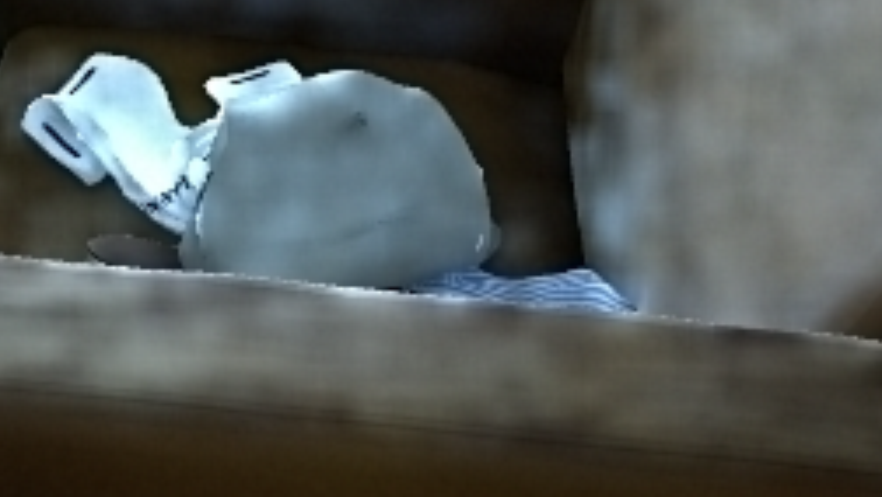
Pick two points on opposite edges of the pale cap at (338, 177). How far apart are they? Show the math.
Real size ≈ 19.9 cm
Opposite edges: (210, 164), (485, 193)
Size in the image = √((485 − 210)² + (193 − 164)²) = 277 px
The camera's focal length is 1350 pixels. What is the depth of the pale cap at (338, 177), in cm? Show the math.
Distance = focal length × real size ÷ size in the image = 1350 × 19.9 ÷ 277 = 97.0 cm
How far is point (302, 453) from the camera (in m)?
0.597
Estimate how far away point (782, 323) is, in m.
0.739
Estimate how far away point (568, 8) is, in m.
1.217
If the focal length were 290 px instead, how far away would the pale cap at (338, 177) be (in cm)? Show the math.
Distance = focal length × real size ÷ size in the image = 290 × 19.9 ÷ 277 = 20.8 cm
